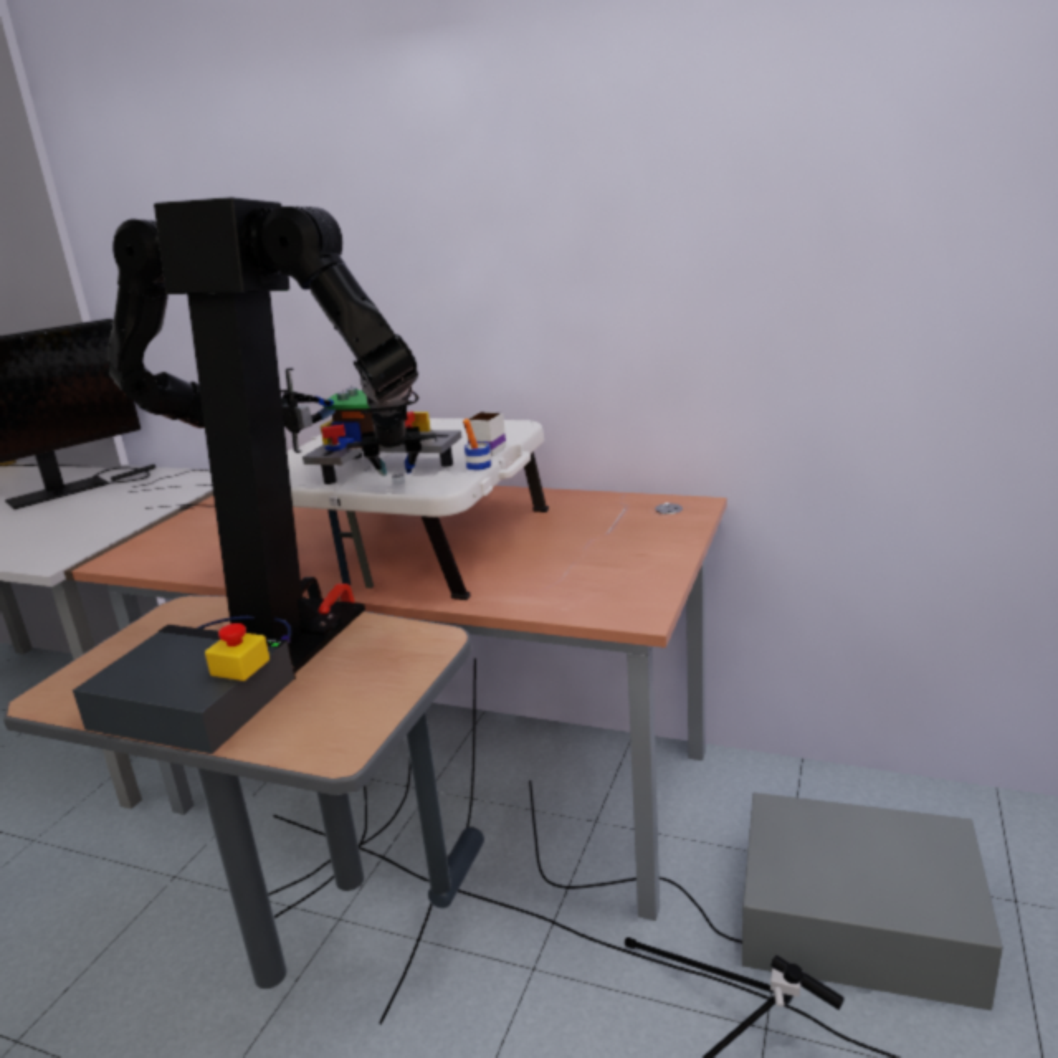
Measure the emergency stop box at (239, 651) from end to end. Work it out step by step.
Physical span: about 7.5 cm
Endpoints: (223, 677), (251, 634)
Apparent span = sqrt((251 - 223)^2 + (677 - 634)^2) = 51 px
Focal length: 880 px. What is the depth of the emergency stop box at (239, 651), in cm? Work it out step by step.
Depth = focal length * physical span / apparent span = 880 * 7.5 / 51 = 129.4 cm
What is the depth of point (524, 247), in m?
2.06
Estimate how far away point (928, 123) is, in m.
1.69
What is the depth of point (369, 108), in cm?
206.3
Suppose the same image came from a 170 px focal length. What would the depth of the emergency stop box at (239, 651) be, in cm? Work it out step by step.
Depth = focal length * physical span / apparent span = 170 * 7.5 / 51 = 25.0 cm
